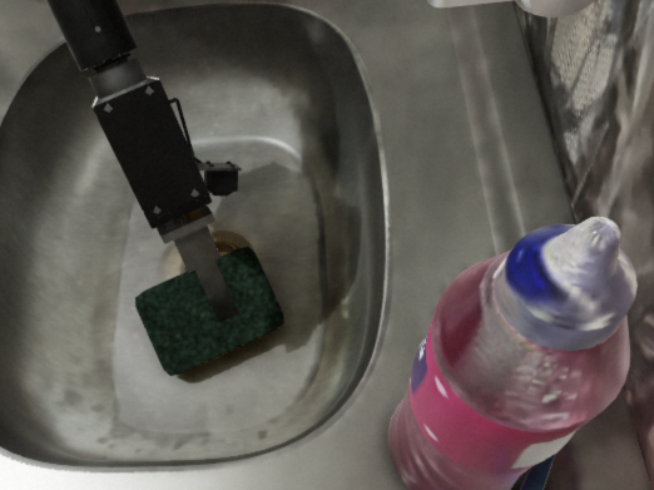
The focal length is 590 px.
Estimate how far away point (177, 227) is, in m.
0.390
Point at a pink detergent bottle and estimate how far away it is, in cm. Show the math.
Location: (461, 437)
Opposite edges: (418, 349), (572, 434)
Span in the image = sqrt((572 - 418)**2 + (434 - 349)**2) = 176 px
Physical span ~ 6.0 cm
Depth = focal length * physical span / span in the image = 590 * 6.0 / 176 = 20.1 cm
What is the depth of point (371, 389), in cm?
34.9
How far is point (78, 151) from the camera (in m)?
0.581
